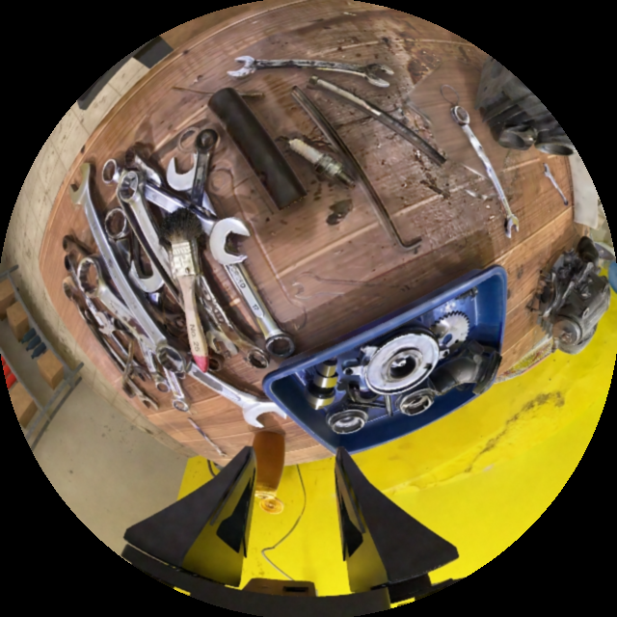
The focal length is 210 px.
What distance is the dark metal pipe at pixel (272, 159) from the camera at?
Approximately 120 millimetres.
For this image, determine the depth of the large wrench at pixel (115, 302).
Approximately 161 millimetres.
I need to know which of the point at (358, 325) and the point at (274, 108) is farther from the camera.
The point at (358, 325).
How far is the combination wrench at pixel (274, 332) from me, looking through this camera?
Approximately 205 millimetres.
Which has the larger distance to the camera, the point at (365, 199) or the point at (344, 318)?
The point at (344, 318).
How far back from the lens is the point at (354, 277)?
Approximately 189 millimetres.
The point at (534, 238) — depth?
Approximately 167 millimetres.
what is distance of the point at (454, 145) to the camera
Approximately 129 millimetres.
